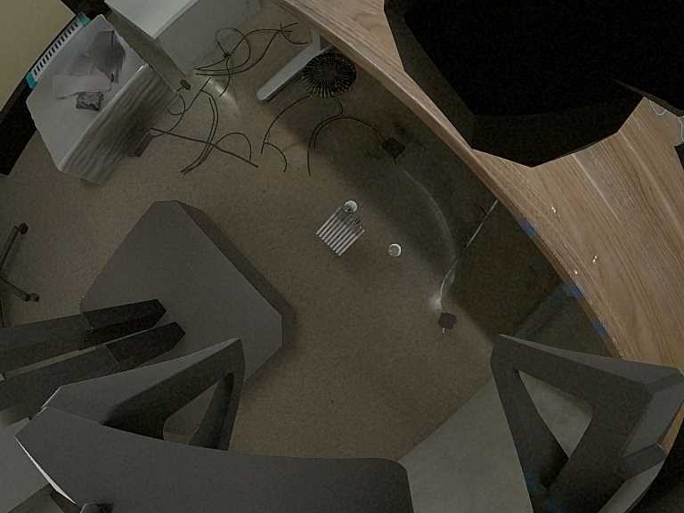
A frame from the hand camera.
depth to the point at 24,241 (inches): 47
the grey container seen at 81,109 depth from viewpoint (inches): 36
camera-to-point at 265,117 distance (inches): 47
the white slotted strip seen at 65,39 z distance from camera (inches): 36
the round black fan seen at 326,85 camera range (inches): 45
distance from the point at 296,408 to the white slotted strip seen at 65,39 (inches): 75
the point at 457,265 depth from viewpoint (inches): 47
